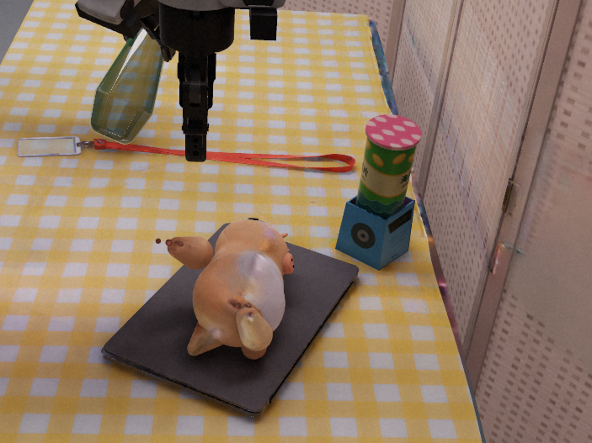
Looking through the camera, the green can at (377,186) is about 113 centimeters away.
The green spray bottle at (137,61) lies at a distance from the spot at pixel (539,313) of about 72 centimeters.
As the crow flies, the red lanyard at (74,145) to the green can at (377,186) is 55 centimeters.
